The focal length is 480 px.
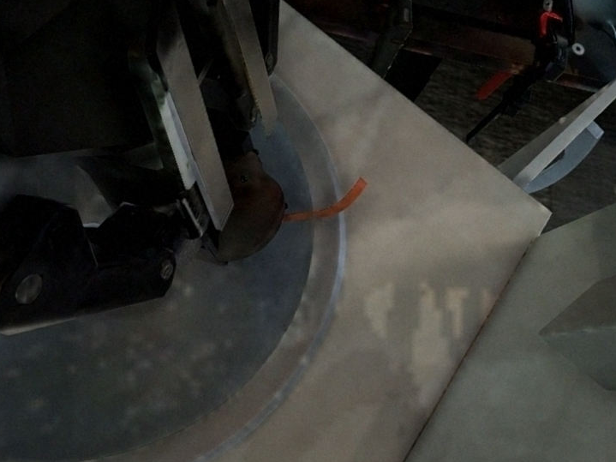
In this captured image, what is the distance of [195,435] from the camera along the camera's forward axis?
0.141m

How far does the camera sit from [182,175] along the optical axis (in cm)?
11.4

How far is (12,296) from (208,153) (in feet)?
0.174

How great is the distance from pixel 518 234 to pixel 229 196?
0.114 m

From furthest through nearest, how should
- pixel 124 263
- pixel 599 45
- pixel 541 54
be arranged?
pixel 599 45 → pixel 541 54 → pixel 124 263

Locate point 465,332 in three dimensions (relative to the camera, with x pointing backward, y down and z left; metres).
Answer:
(-0.168, 0.035, -0.055)

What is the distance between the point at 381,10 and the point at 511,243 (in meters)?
0.535

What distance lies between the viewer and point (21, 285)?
0.262ft

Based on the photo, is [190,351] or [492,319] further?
[190,351]

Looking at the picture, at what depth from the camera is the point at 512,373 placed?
0.435 feet

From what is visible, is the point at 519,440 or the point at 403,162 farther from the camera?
the point at 403,162

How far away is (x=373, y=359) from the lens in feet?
0.522

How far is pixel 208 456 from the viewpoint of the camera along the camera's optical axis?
0.462 feet

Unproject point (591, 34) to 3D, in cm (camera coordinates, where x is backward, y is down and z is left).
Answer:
(-68.5, -28.4, -41.1)

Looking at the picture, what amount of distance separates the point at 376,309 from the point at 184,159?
8.6 cm

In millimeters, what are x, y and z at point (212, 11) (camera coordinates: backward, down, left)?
(-107, -49, 21)

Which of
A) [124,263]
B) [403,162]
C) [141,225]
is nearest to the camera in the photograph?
[124,263]

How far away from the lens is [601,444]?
0.089 meters

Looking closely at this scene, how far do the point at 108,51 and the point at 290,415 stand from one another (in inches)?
4.45

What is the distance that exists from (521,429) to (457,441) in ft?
0.082

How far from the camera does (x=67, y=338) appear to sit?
195 millimetres

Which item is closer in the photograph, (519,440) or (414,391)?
(519,440)

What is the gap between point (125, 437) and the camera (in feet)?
0.505
